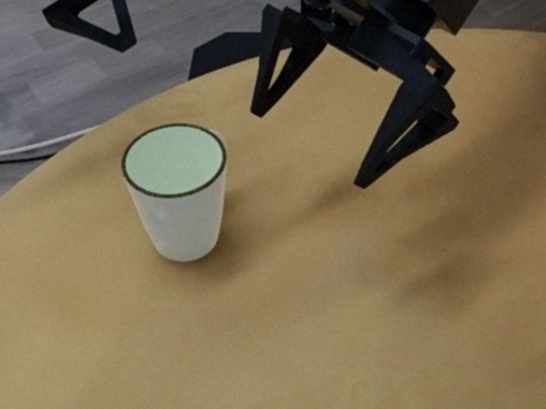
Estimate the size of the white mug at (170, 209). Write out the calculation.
Physical size: about 10.8 cm
Opposite edges: (168, 258), (176, 123)
Apparent size = sqrt((176 - 168)^2 + (258 - 123)^2) = 135 px
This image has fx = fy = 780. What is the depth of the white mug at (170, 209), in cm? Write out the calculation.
Depth = focal length * physical size / apparent size = 780 * 10.8 / 135 = 62.4 cm
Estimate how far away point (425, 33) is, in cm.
52.9
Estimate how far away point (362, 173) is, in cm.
51.4
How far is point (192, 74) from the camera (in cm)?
159.1
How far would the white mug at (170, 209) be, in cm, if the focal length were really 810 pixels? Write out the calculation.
Depth = focal length * physical size / apparent size = 810 * 10.8 / 135 = 64.8 cm
